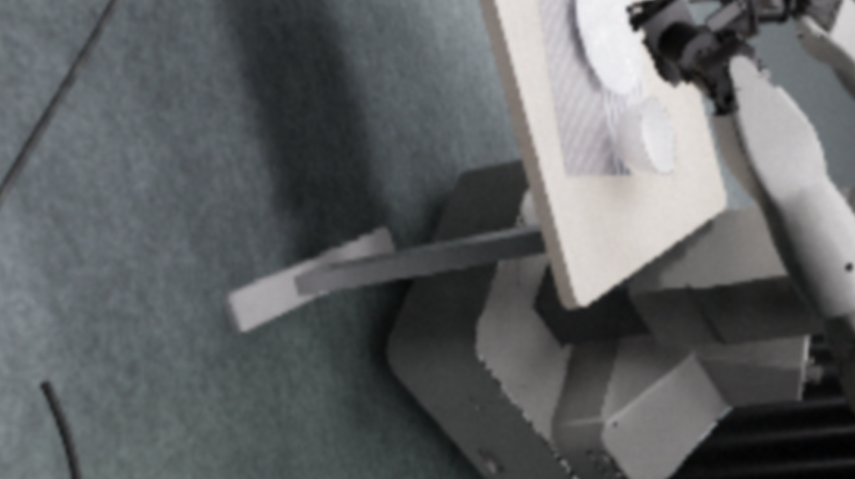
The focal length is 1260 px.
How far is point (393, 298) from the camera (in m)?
2.351
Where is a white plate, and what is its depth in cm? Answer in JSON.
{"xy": [624, 73], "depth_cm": 192.2}
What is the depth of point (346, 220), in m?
2.275
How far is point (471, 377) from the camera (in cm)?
216.8
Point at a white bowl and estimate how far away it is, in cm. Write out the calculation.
Position in the image: (656, 158)
Edges: (643, 97), (643, 175)
Size in pixels = 175 - 97 = 78 px
Actual size: about 11.3 cm
Depth = focal length * actual size / size in pixels = 1260 * 11.3 / 78 = 182.5 cm
